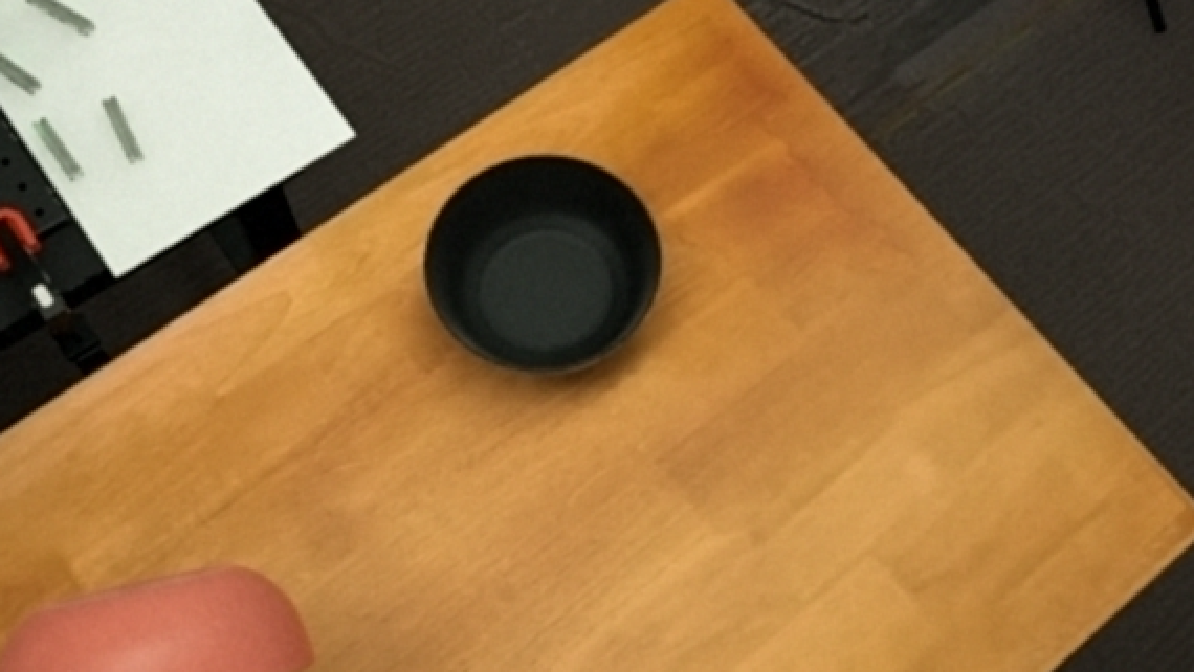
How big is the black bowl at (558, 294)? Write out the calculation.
Physical size ≈ 16.9 cm
Opposite edges: (423, 264), (661, 264)
Apparent size = 661 - 423 = 238 px
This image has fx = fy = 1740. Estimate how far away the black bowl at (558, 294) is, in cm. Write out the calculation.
Depth = focal length · physical size / apparent size = 1740 · 16.9 / 238 = 123.6 cm
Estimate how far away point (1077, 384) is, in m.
1.307
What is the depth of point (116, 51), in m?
1.338
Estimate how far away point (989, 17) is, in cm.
231.3
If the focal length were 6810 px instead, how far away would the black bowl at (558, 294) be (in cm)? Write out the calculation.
Depth = focal length · physical size / apparent size = 6810 · 16.9 / 238 = 483.6 cm
